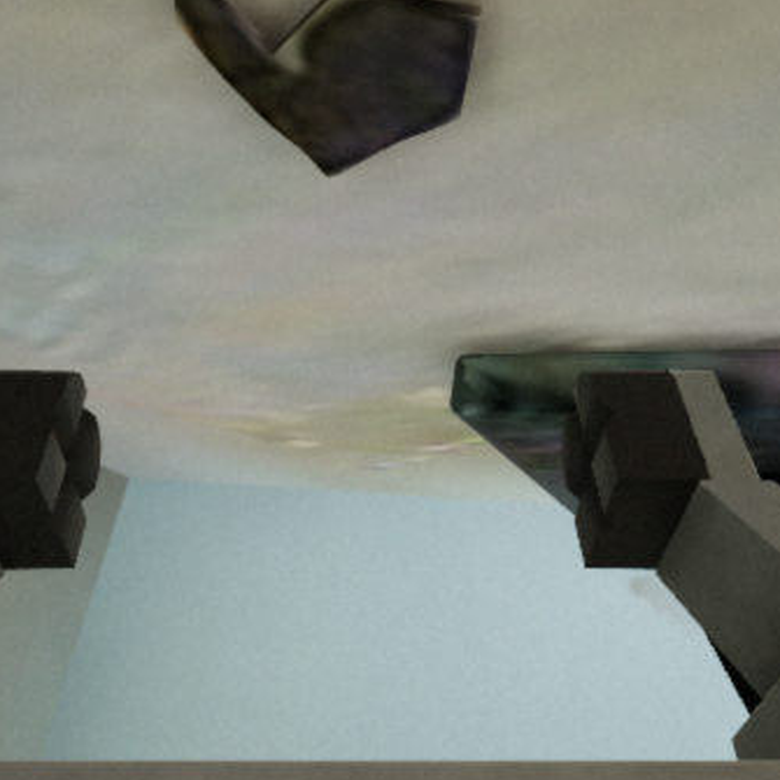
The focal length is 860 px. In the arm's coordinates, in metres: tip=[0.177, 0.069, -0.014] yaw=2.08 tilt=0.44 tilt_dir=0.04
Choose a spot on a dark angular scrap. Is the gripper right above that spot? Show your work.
Dark angular scrap: at (355, 96)
Spot straight below the gripper: (416, 24)
Gap right in the image: about -0.009 m
Gap up in the image: about -0.020 m
Image right, in the arm's axes = (cos(yaw), sin(yaw)) = (cos(2.08), sin(2.08)) = (-0.487, 0.873)
Image up, in the arm's axes = (-sin(yaw), cos(yaw)) = (-0.873, -0.487)
Move = gap right * image right + gap up * image up = -0.009 * (-0.487, 0.873) + (-0.020) * (-0.873, -0.487) = (0.022, 0.002) m
New position = tip + move = (0.177, 0.069) + (0.022, 0.002) = (0.199, 0.071) m
Length of the move = sqrt(0.022^2 + 0.002^2) = 0.022 m
Lined up (within 0.02 m)? 0.022 >= 0.02, so no
